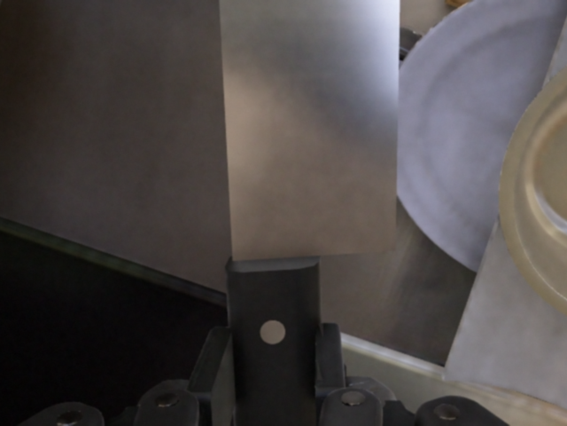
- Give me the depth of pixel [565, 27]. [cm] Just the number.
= 31.7
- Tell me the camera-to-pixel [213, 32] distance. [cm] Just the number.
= 38.6
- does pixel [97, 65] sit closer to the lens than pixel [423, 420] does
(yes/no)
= No
